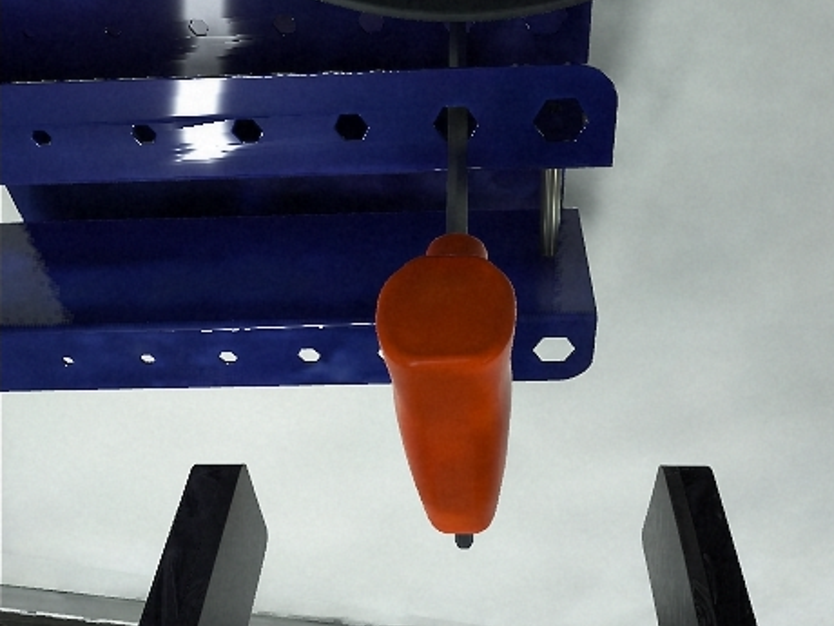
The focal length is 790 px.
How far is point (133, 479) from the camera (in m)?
0.386
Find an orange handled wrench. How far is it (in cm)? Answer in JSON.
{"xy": [441, 383], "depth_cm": 10.7}
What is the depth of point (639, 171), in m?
0.266
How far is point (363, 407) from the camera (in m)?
0.349
